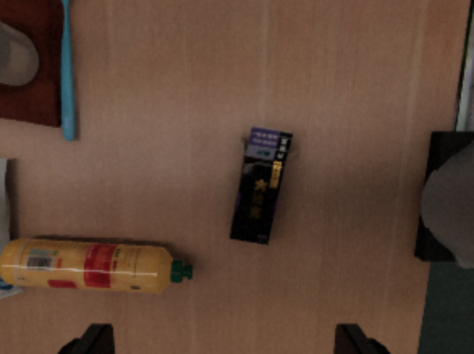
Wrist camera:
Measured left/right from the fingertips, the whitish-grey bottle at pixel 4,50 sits nine inches to the left.
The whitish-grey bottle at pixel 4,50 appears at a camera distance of thirteen inches.
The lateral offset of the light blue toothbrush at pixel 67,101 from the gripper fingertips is eight inches to the left.
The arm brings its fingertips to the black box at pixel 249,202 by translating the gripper one inch to the right, zero inches up and eleven inches forward.
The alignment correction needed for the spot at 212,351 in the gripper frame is one inch to the left and nine inches down.
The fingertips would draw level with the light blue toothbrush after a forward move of eleven inches.
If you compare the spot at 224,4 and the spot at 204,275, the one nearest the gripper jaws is the spot at 204,275.
